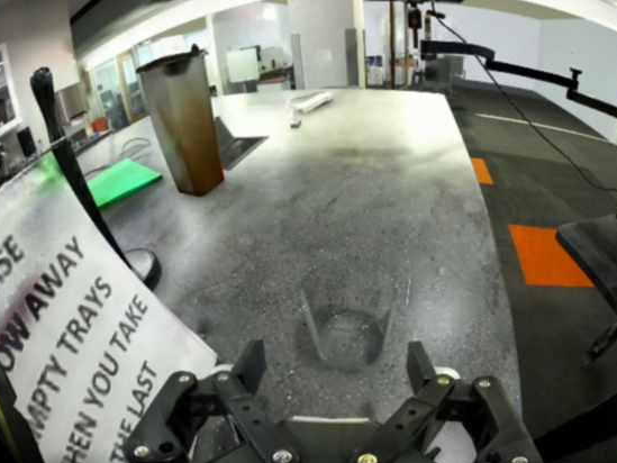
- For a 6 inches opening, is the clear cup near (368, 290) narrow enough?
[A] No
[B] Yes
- B
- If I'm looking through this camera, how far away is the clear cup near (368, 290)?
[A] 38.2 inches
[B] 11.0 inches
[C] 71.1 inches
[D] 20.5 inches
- B
